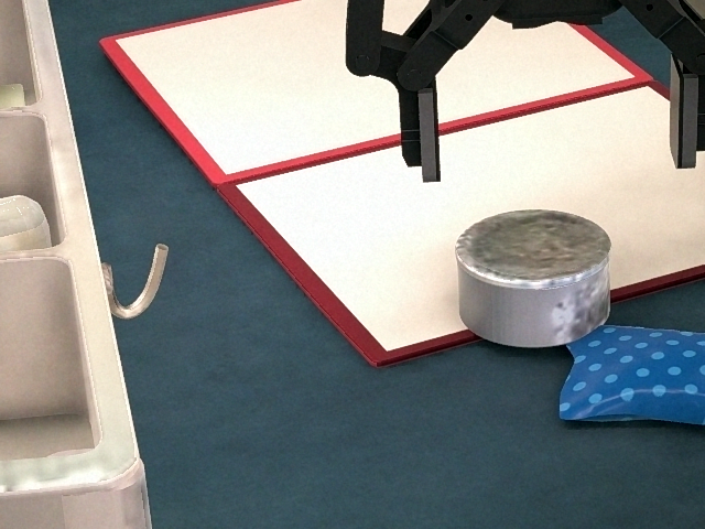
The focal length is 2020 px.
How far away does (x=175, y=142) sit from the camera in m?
0.91

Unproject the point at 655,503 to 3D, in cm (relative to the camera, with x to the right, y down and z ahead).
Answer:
(10.1, 7.9, 67.2)

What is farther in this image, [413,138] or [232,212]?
[232,212]

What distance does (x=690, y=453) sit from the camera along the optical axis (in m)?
0.70

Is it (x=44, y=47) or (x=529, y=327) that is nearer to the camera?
(x=44, y=47)

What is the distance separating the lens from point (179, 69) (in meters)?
0.96

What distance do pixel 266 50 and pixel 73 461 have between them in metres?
0.70

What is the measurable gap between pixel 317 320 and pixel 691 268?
0.15 m

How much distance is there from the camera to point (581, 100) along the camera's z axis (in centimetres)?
92.7

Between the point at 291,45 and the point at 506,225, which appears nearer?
the point at 506,225

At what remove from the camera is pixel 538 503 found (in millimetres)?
674

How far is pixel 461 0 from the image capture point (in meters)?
0.69

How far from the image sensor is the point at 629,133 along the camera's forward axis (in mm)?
896

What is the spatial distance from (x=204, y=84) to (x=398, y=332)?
232 mm

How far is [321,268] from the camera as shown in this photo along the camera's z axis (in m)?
0.80

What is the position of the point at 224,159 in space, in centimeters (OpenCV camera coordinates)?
(-5.6, -4.6, 88.5)

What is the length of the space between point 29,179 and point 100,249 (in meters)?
0.44
